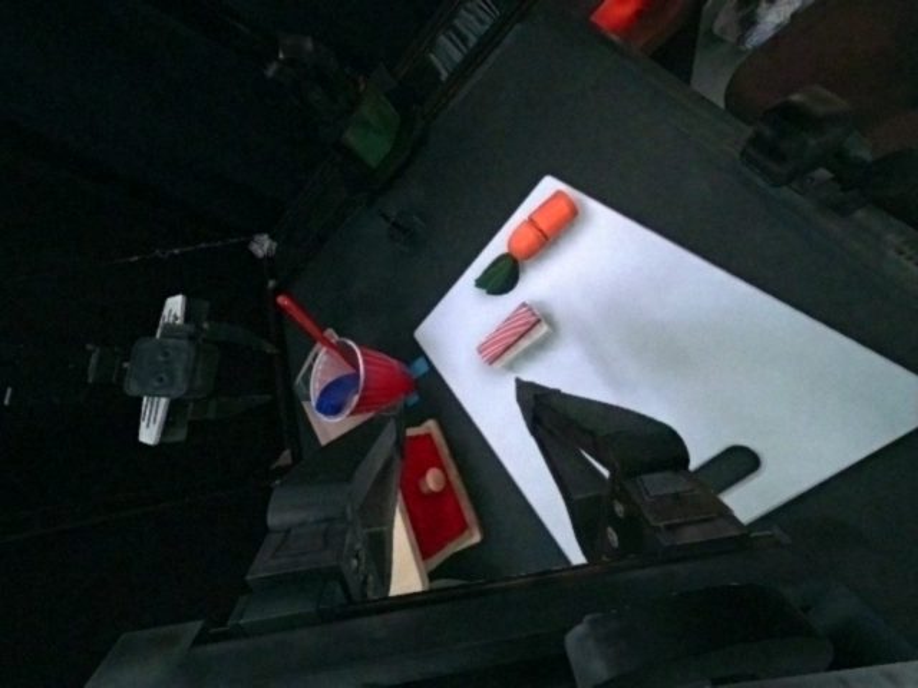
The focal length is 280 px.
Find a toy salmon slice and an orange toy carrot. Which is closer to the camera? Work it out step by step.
Toy salmon slice: pixel (522, 316), depth ≈ 29.4 cm
Orange toy carrot: pixel (495, 284), depth ≈ 33.9 cm
Compare the depths: 29.4 < 33.9
Closer to the camera: toy salmon slice
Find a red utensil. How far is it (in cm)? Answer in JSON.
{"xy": [347, 364], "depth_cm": 34.8}
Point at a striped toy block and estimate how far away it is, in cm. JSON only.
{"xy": [540, 336], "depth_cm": 29.1}
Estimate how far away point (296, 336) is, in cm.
61.3
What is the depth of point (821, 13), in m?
0.368
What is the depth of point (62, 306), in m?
0.402
